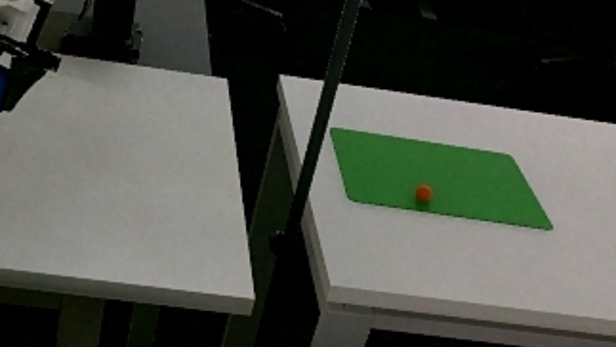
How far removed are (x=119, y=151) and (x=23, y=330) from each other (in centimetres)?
88.0

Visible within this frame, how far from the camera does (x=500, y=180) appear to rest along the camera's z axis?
59.64 inches

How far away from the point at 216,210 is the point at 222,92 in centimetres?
36.3

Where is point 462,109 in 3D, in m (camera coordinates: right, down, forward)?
(0.263, -0.109, 1.726)

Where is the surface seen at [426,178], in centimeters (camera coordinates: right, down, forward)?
(17.2, 0.8, 146.4)

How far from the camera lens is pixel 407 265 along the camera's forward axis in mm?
1249

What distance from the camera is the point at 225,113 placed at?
59.76 inches

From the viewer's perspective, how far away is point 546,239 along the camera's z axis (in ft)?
4.570

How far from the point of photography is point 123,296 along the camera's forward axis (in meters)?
1.095

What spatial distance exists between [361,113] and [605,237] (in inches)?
16.69

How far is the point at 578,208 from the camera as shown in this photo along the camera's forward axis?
4.912 ft

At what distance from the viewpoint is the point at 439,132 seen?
1.623m

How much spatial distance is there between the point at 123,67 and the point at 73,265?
0.563 m

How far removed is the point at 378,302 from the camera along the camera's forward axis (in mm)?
1194
